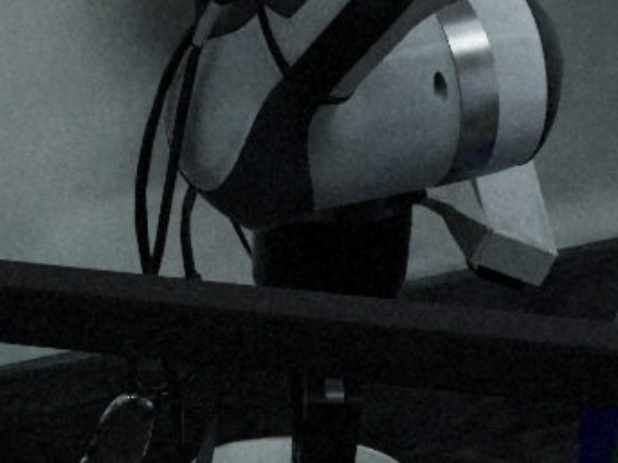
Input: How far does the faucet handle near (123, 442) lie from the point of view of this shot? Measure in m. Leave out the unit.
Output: 2.20
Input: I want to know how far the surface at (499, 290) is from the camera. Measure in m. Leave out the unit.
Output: 2.46
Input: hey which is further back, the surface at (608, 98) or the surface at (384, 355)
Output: surface at (608, 98)
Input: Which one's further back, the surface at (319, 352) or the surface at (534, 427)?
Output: surface at (534, 427)
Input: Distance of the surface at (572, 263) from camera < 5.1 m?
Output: Yep
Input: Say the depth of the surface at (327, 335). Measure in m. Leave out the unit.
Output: 1.13
